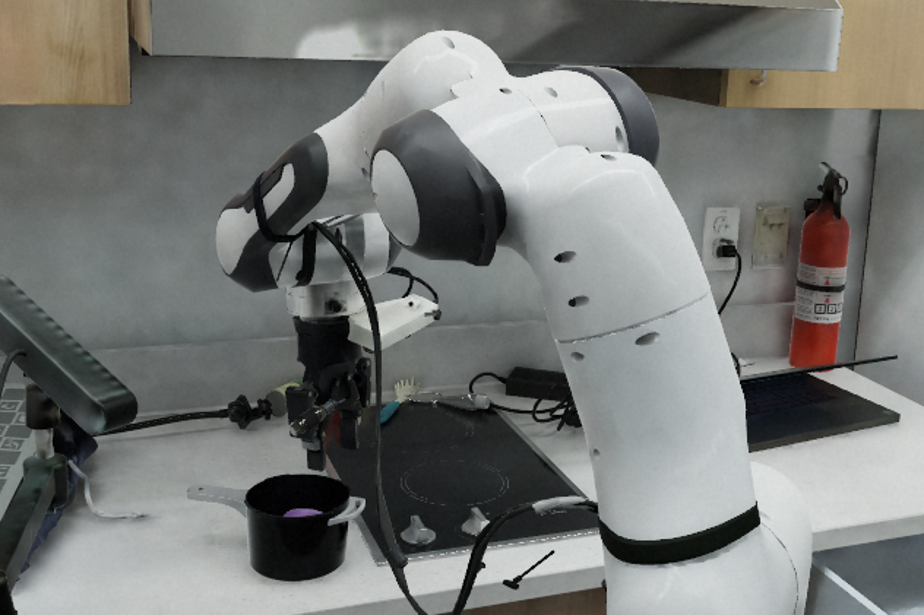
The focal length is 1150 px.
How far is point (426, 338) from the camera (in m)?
1.84
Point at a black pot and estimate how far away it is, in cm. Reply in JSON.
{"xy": [268, 539], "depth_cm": 123.7}
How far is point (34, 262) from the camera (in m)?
1.61
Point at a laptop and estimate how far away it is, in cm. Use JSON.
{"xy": [778, 405], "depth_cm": 182.5}
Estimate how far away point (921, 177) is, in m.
1.97
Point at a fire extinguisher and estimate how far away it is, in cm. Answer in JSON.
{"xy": [834, 234], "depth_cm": 199.2}
